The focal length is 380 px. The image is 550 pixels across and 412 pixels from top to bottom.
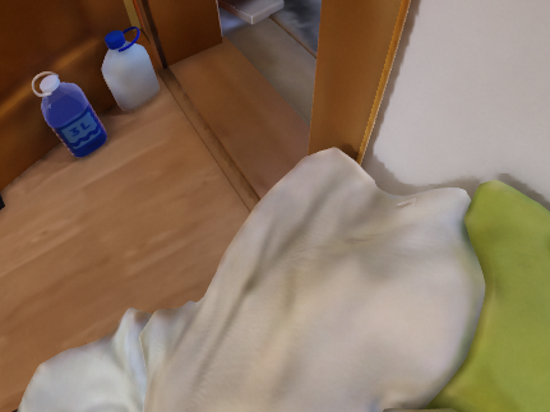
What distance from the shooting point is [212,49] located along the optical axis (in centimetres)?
119.9

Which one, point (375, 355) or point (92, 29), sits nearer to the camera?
point (375, 355)

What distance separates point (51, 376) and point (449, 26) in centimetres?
45.3

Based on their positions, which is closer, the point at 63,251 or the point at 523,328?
the point at 523,328

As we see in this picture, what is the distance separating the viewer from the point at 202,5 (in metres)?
1.040

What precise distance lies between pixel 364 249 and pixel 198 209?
2.508 ft

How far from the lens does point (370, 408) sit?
0.155 meters

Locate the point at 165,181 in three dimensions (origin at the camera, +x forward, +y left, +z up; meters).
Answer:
(0.990, 0.294, 0.065)

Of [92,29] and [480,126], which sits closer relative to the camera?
[480,126]

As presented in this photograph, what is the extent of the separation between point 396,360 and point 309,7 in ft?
4.738

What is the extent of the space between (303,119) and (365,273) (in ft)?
3.026

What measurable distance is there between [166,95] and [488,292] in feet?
3.728

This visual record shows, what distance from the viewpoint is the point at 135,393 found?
0.926 ft

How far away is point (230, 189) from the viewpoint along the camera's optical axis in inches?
38.45

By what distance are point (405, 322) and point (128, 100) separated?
42.62 inches

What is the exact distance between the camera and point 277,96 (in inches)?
42.98

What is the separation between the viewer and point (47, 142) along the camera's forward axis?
3.323 feet

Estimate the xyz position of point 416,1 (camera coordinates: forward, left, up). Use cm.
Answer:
(21.4, -9.3, 13.4)

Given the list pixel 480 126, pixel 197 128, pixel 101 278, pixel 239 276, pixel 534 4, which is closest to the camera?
pixel 534 4

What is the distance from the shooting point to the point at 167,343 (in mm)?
289

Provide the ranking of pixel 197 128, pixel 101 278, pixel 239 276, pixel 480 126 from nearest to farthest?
pixel 480 126 < pixel 239 276 < pixel 101 278 < pixel 197 128

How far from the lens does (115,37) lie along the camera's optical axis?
34.94 inches

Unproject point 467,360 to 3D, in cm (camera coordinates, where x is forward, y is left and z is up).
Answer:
(15.3, -9.1, -7.2)
